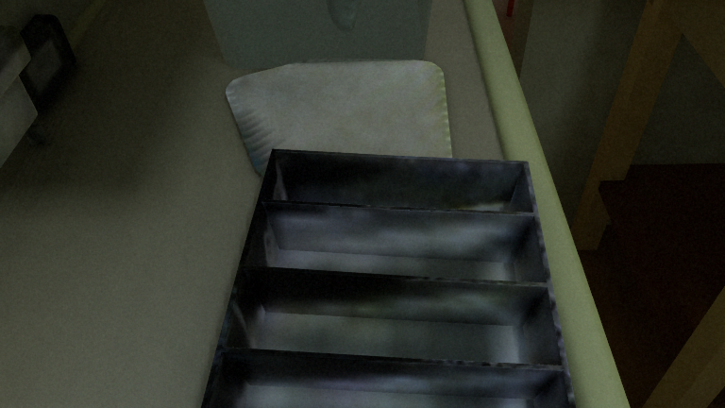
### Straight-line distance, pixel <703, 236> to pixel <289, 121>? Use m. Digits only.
1.1

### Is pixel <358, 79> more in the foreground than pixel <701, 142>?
Yes

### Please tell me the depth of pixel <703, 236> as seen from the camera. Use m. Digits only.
1.3

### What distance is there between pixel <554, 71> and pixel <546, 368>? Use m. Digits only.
1.1

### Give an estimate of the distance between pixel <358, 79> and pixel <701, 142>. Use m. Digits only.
1.2

